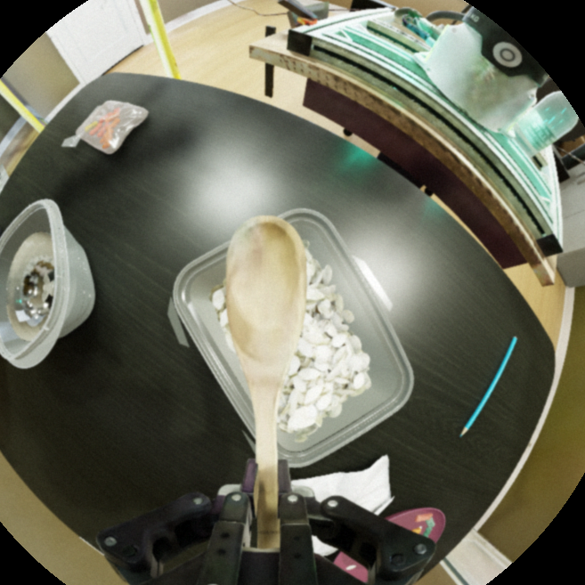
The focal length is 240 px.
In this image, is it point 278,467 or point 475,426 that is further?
point 475,426

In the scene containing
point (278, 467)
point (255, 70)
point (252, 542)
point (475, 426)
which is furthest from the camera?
point (255, 70)

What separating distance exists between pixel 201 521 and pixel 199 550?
11.46 inches

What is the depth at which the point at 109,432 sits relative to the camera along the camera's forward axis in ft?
0.647

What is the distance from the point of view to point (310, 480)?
0.700 feet

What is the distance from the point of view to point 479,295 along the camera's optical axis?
10.57 inches

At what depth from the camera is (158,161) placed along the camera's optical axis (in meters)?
0.245

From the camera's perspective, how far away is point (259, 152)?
0.848ft

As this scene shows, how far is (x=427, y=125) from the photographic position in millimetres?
234

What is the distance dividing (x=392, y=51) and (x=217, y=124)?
0.284 meters

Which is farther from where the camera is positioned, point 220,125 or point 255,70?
point 255,70

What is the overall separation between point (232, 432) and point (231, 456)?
31 mm

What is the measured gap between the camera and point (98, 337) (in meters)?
0.211

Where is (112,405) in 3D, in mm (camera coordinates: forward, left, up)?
(203, 204, -129)

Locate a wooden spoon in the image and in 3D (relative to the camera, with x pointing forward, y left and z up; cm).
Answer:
[250, 290], at (13.4, 2.3, 0.1)

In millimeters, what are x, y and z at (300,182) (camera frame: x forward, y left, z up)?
(258, -10, 124)

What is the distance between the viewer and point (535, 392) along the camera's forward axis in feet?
0.879

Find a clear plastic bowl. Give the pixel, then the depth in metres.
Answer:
[66, 307], 0.141 metres

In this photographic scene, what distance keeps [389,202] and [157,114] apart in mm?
351
